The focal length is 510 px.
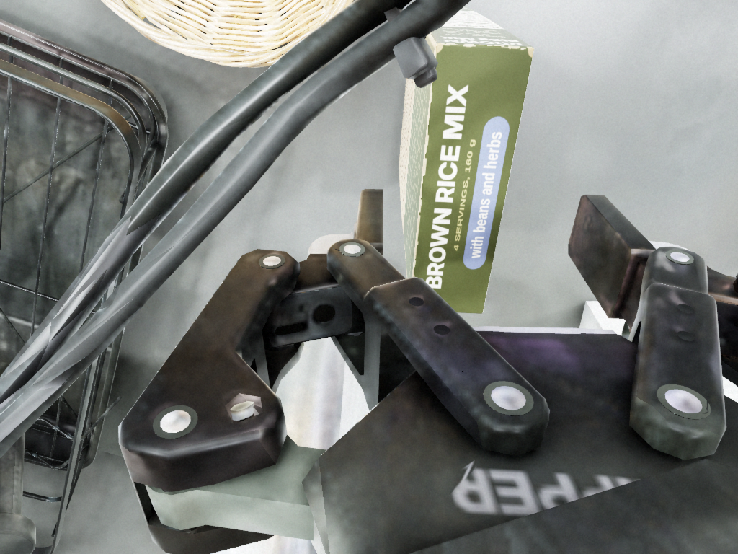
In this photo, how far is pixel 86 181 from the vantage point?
358mm

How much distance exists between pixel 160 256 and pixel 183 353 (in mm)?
17

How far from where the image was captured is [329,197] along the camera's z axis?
0.376 metres

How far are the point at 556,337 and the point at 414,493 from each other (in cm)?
4.6

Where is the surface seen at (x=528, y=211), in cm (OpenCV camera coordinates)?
(11.8, -4.8, 37.8)

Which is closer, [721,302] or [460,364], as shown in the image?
[460,364]

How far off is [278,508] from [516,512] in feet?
0.111

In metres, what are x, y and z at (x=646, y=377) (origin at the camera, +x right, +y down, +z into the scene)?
(0.043, 0.016, 0.079)

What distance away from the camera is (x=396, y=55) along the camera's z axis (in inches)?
2.68

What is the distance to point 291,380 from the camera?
1.049 ft

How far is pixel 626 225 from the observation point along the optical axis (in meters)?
0.139

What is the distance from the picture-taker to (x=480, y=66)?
0.532 ft

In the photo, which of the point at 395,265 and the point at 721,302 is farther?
the point at 395,265

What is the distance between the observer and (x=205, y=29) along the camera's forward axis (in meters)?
0.280

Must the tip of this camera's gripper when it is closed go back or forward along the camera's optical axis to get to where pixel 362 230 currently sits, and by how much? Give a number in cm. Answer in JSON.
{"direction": "back", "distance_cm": 3.5}

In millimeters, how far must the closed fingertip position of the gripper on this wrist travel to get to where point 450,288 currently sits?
46

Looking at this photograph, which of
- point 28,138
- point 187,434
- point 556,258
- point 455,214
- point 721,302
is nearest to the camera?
point 187,434

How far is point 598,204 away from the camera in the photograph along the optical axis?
0.150 meters

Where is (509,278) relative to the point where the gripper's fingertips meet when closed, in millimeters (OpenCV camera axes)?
(77, 23, 240)

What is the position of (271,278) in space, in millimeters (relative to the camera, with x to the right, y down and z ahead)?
(-21, 0, 110)

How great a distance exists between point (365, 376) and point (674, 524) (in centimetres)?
7.7

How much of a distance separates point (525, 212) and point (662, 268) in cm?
27.2

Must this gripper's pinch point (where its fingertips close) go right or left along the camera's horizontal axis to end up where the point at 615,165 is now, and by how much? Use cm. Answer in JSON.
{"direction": "right", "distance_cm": 13.7}

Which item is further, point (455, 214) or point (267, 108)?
point (455, 214)

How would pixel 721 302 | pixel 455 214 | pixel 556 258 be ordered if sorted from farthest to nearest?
pixel 556 258 > pixel 455 214 > pixel 721 302

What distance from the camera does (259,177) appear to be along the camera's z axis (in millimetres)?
83
